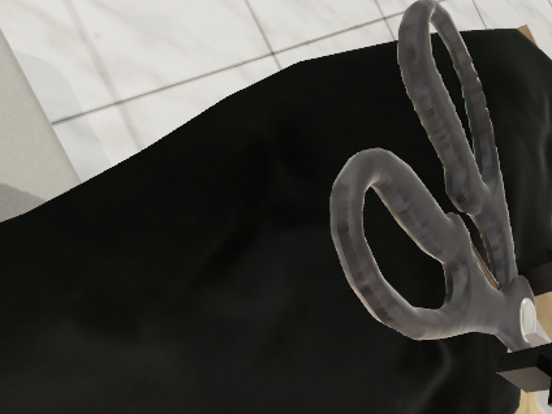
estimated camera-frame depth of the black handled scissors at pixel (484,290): 20.1 centimetres
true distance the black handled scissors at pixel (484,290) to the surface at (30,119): 72.5 centimetres
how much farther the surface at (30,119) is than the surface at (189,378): 56.1 centimetres
